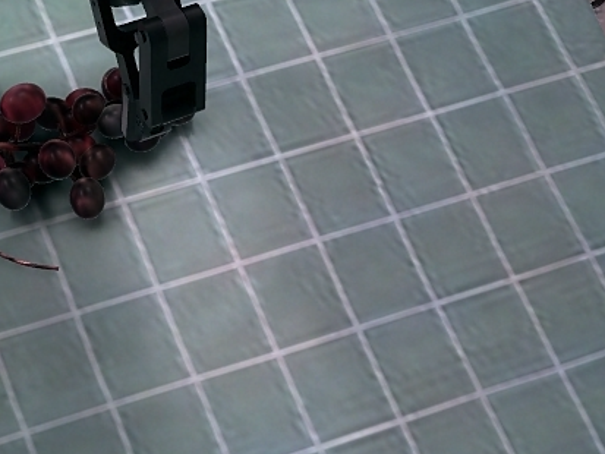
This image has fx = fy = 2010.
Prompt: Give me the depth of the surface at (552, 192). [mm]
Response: 969

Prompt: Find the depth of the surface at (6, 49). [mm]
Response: 978

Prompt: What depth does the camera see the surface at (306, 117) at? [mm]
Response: 977

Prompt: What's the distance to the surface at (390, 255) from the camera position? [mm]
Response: 943

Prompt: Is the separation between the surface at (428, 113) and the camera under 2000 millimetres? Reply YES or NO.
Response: YES

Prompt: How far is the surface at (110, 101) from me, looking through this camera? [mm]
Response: 952

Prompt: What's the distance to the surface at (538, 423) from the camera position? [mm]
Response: 907

